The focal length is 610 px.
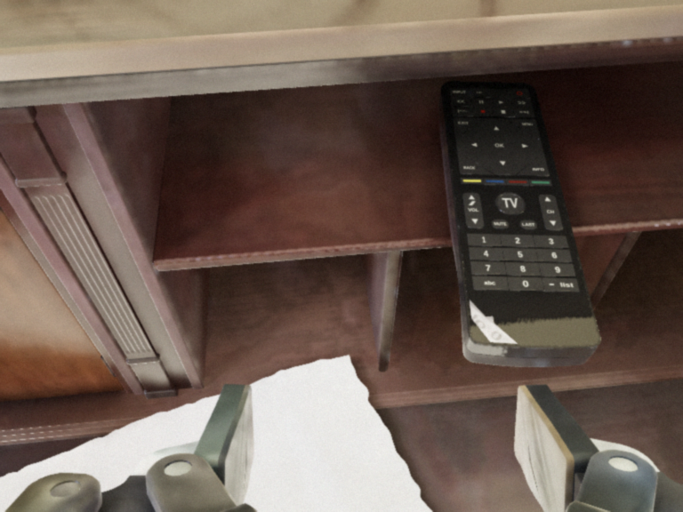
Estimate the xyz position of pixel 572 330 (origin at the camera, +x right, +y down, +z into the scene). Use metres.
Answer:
(0.087, 0.028, 0.229)

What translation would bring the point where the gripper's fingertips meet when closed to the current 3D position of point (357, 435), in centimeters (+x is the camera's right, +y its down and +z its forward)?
(-0.2, 6.6, 19.4)

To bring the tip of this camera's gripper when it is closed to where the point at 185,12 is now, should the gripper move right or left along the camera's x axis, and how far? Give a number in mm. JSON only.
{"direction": "left", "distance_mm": 61}

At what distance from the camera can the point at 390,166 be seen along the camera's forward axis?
31.6 centimetres

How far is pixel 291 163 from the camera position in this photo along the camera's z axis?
318 millimetres

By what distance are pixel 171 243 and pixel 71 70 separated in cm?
11.5

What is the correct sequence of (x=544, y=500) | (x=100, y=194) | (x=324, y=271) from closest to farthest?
(x=544, y=500)
(x=100, y=194)
(x=324, y=271)

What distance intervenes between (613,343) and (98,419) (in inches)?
13.10

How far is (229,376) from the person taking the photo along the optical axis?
0.389m

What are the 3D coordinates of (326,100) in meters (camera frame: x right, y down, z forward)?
(-0.008, -0.089, 0.348)

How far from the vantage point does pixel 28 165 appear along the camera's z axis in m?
0.221

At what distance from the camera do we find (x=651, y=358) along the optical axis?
0.395 metres

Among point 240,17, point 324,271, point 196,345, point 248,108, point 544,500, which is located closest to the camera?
point 544,500

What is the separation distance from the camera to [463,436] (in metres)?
0.370

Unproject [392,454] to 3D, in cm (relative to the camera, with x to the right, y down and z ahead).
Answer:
(3.0, 11.6, 35.5)

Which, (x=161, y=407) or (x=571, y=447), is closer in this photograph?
(x=571, y=447)

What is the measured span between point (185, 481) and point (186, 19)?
14.1 cm

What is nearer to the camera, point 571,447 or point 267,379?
point 571,447

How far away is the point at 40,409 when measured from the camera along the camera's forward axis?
0.376m

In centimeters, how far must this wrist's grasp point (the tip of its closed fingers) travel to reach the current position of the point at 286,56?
10.8

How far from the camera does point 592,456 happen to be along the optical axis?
11.8cm

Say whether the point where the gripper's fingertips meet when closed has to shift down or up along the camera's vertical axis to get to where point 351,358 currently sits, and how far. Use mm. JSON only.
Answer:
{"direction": "down", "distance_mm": 26}

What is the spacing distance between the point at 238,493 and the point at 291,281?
0.981 feet

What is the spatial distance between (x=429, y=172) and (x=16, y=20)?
195mm

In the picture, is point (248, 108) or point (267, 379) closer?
point (248, 108)

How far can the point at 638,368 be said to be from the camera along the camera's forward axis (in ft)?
1.281

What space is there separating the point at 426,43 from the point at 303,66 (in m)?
0.039
